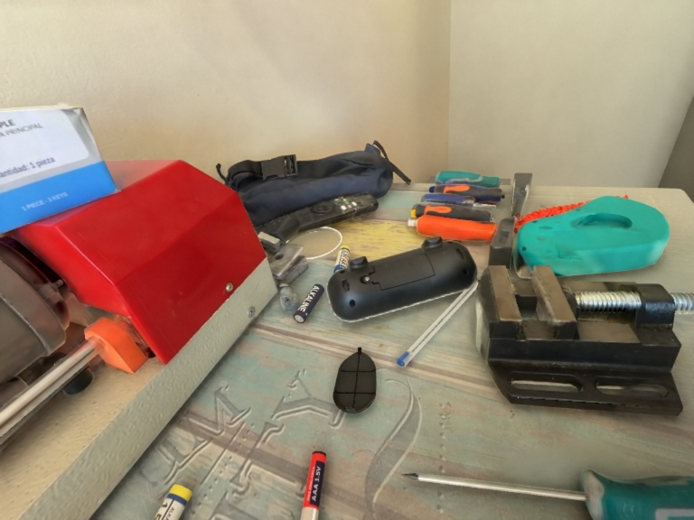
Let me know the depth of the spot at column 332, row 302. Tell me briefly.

0.335 m, roughly.

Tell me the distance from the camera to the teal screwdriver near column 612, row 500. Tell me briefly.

It's roughly 0.181 m from the lens.

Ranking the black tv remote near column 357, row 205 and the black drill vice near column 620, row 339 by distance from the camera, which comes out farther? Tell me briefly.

I'd go with the black tv remote.

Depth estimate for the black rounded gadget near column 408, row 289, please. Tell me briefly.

Around 0.330 m.

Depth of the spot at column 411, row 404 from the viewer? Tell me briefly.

It's roughly 0.266 m from the lens.

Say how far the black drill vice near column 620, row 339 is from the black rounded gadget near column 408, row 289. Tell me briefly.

The distance is about 0.162 m.

